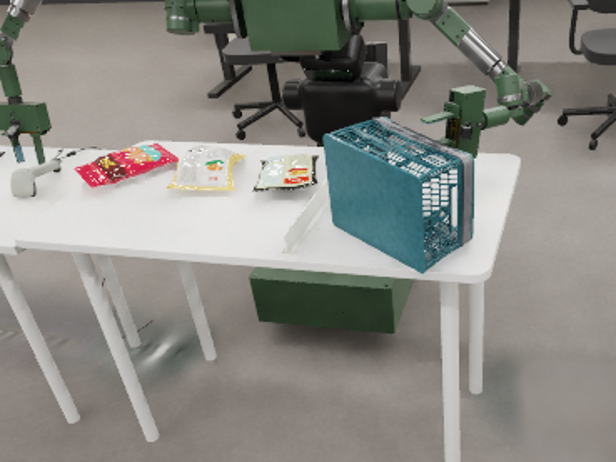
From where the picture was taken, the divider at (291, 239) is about 1.50 metres away.
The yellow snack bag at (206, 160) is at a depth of 1.85 metres.
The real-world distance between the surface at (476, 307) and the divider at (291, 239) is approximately 0.70 metres.
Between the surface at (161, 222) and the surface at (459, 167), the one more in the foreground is the surface at (459, 167).
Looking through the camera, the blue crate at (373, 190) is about 1.40 metres away.
